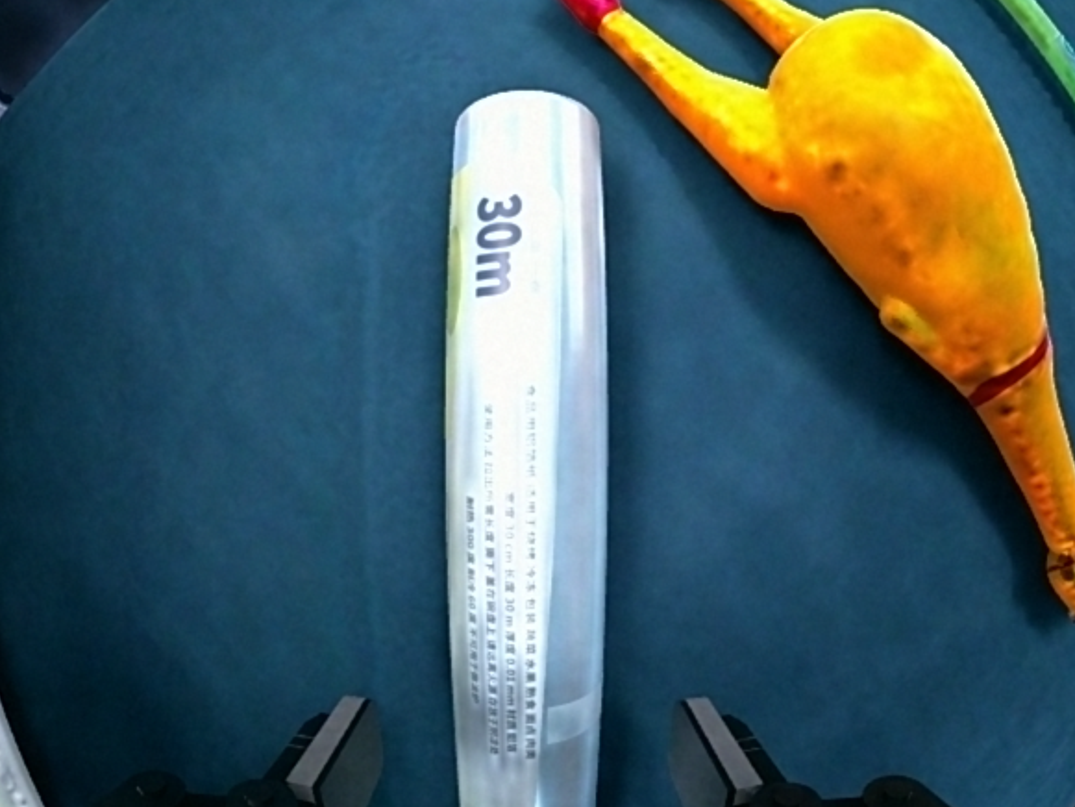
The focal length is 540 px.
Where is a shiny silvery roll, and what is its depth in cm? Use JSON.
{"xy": [530, 720], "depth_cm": 10.3}
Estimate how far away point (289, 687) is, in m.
0.14
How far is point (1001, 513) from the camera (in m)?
0.14
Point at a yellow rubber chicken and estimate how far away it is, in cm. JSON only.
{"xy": [953, 289], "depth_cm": 10.4}
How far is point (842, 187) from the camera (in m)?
0.11
